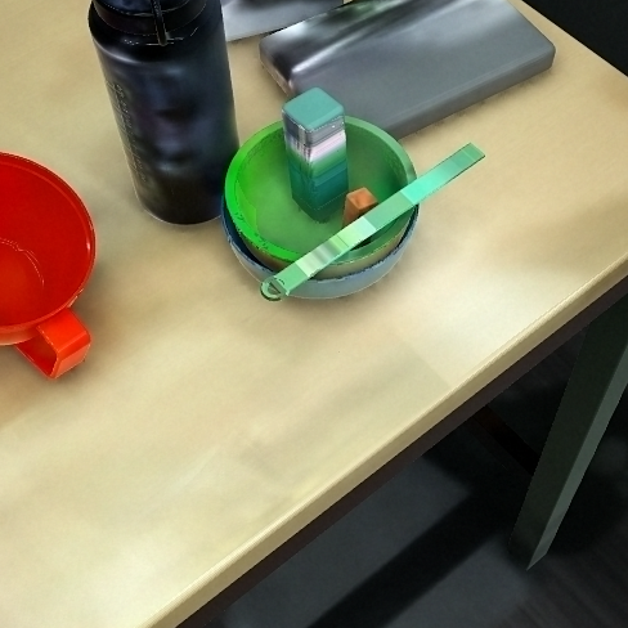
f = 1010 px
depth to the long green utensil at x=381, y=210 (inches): 28.8
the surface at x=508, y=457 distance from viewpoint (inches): 56.8
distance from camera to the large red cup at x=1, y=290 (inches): 30.3
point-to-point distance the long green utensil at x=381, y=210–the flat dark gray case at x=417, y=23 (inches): 9.7
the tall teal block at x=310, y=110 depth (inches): 28.7
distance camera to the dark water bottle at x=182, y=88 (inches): 27.0
